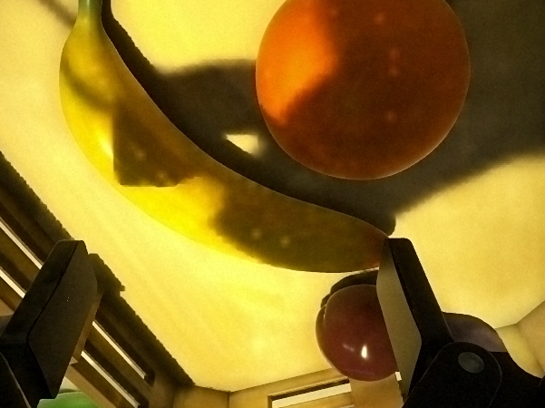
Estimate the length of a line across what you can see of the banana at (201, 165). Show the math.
Physical span: about 14.1 cm
Edge pixels: (66, 41), (316, 271)
Span in pixels = sqrt((316 - 66)^2 + (271 - 41)^2) = 340 px
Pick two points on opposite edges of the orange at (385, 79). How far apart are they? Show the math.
Physical span: about 6.6 cm
Edge pixels: (262, 38), (463, 105)
Span in pixels = sqrt((463 - 262)^2 + (105 - 38)^2) = 212 px
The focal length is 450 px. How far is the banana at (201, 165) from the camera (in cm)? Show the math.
Distance = focal length * physical span / span in pixels = 450 * 14.1 / 340 = 18.7 cm
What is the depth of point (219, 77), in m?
0.195
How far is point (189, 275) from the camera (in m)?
0.263
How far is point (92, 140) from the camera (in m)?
0.171
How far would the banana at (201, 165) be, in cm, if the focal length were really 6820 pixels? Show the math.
Distance = focal length * physical span / span in pixels = 6820 * 14.1 / 340 = 282.8 cm
